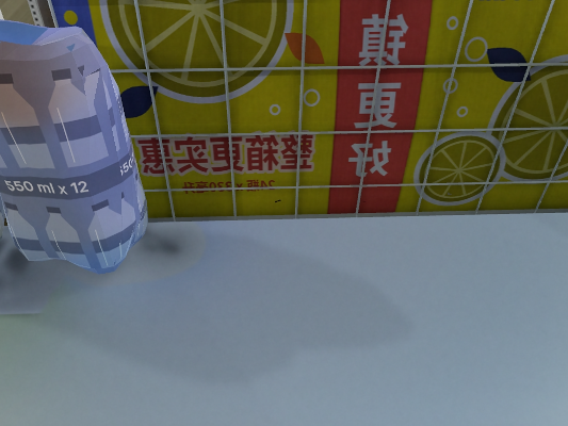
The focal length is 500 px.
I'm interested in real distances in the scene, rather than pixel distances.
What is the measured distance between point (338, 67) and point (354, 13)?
0.051 meters

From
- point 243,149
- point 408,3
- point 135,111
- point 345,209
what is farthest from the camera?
point 345,209

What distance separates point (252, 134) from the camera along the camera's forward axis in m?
0.541

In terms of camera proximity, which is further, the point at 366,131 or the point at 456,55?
the point at 366,131

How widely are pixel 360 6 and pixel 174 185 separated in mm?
284

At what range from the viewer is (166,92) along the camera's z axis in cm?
51.7

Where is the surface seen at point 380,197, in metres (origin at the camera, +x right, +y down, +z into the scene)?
(0.119, -0.019, 0.622)

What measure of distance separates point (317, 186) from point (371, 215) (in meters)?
0.087

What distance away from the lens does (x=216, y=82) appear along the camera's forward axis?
0.513m

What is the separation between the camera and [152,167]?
0.574m

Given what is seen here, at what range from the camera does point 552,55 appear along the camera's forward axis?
51.7 cm

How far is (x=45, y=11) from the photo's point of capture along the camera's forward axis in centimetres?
102.2

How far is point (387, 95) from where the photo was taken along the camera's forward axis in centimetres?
53.2

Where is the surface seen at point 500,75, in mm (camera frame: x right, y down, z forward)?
(223, -143, 526)

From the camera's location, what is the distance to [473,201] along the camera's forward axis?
0.635 m

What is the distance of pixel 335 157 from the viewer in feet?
1.898

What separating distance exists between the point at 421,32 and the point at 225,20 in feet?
0.625

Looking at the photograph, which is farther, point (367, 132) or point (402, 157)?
point (402, 157)

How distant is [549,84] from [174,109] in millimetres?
394

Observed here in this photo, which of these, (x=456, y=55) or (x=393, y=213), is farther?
(x=393, y=213)

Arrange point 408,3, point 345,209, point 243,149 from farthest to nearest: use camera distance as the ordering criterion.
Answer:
point 345,209
point 243,149
point 408,3

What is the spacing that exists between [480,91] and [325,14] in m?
0.186

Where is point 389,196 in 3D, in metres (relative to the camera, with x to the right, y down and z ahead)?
(0.129, -0.020, 0.622)
